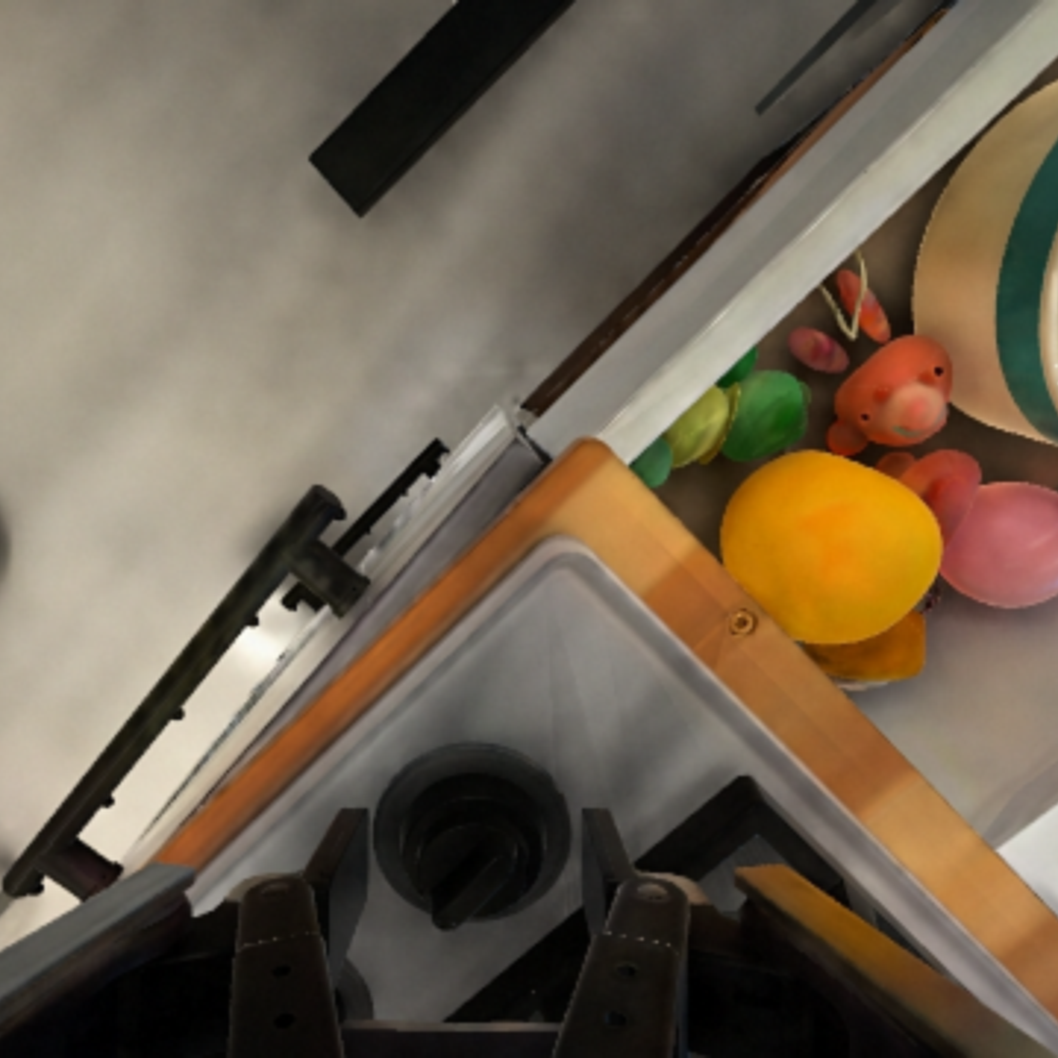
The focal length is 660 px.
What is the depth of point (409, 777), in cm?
15.8
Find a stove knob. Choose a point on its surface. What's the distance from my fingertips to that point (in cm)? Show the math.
Where the fingertips would meet: at (474, 837), depth ≈ 15.8 cm
Stove knob: at (480, 862), depth ≈ 14.3 cm
Ahead = object depth - fingertip depth = 14.3 - 15.8 = -1.5 cm
Right of the fingertips ≈ 0.2 cm
Down from the fingertips ≈ -0.1 cm
Distance = √(ahead² + right² + down²) = √((-1.5)² + 0.2² + (-0.1)²) = 1.5 cm
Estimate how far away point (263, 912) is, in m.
0.103
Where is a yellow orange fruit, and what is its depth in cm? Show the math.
Position in the image: (839, 586)
Opposite edges: (758, 470), (904, 616)
Size in pixels = √((904 - 758)² + (616 - 470)²) = 206 px
Actual size ≈ 6.0 cm
Distance = focal length × actual size / size in pixels = 660 × 6.0 / 206 = 19.2 cm
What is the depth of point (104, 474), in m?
0.728
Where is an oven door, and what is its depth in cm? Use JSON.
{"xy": [69, 859], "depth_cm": 25.1}
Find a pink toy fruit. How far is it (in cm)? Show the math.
Position in the image: (1030, 565)
Opposite edges: (989, 605), (1052, 491)
Size in pixels = √((1052 - 989)² + (605 - 491)²) = 130 px
Actual size ≈ 4.3 cm
Distance = focal length × actual size / size in pixels = 660 × 4.3 / 130 = 21.8 cm
